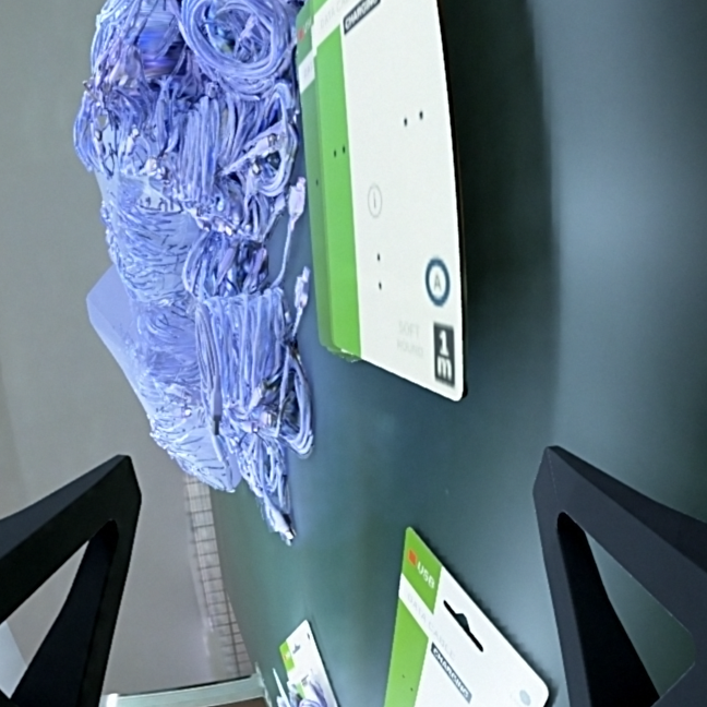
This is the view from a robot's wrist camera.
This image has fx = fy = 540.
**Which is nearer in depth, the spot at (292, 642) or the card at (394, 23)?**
card at (394, 23)

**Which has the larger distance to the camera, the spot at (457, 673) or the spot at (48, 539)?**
spot at (457, 673)

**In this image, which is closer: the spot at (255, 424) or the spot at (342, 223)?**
spot at (342, 223)

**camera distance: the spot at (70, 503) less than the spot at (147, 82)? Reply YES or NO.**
YES

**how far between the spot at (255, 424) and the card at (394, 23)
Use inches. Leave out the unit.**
10.7

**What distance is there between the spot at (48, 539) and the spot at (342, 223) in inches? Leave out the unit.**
6.6

